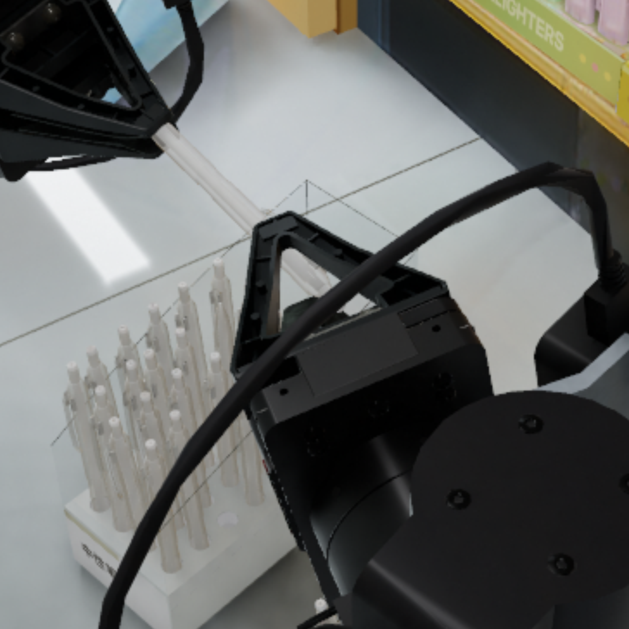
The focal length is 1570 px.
The distance from the camera to the surface at (9, 249) is 95.1 cm.
In this image, the depth of the surface at (607, 394) is roughly 45.0 cm.
Seen from the camera, the surface at (156, 351) lies at a depth of 73.1 cm.
